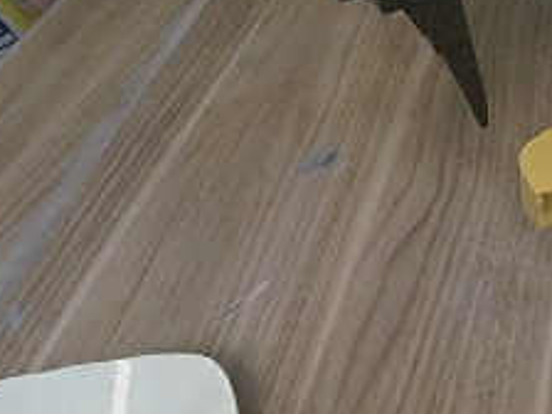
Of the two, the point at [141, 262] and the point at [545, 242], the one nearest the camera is the point at [545, 242].
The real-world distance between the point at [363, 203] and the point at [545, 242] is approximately 0.11 metres.
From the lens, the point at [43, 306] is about 0.37 metres away.
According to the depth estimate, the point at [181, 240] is 0.35 metres from the camera.
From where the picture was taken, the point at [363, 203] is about 0.30 metres away.
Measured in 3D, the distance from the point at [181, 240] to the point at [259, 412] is 0.13 metres.
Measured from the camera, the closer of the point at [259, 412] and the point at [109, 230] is the point at [259, 412].
